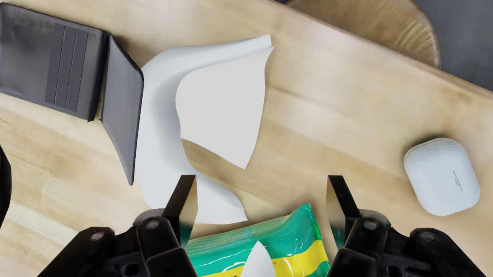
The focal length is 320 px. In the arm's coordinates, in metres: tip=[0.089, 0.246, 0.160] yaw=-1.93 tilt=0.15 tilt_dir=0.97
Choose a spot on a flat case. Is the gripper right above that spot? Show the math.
Flat case: pixel (74, 63)
Going straight down, the gripper lands at: (281, 119)
Offset right in the image: about -0.202 m
Offset up in the image: about 0.050 m
Image right, in the arm's axes = (cos(yaw), sin(yaw)) = (cos(-1.93), sin(-1.93)) = (-0.352, -0.936)
Image up, in the arm's axes = (-sin(yaw), cos(yaw)) = (0.936, -0.352)
Move = offset right * image right + offset up * image up = -0.202 * (-0.352, -0.936) + 0.050 * (0.936, -0.352) = (0.118, 0.171) m
Goal = tip + move = (0.089, 0.246) + (0.118, 0.171) = (0.207, 0.417) m
Length of the move = sqrt(0.118^2 + 0.171^2) = 0.208 m
Lined up (within 0.02 m)? 0.208 >= 0.02, so no
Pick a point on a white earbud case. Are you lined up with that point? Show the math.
White earbud case: pixel (437, 190)
Going straight down, the gripper lands at: (281, 119)
Offset right in the image: about 0.128 m
Offset up in the image: about -0.046 m
Image right, in the arm's axes = (cos(yaw), sin(yaw)) = (cos(-1.93), sin(-1.93)) = (-0.352, -0.936)
Image up, in the arm's axes = (-sin(yaw), cos(yaw)) = (0.936, -0.352)
Move = offset right * image right + offset up * image up = 0.128 * (-0.352, -0.936) + (-0.046) * (0.936, -0.352) = (-0.088, -0.104) m
Goal = tip + move = (0.089, 0.246) + (-0.088, -0.104) = (0.001, 0.142) m
Length of the move = sqrt((-0.088)^2 + (-0.104)^2) = 0.136 m
Lined up (within 0.02 m)? 0.136 >= 0.02, so no
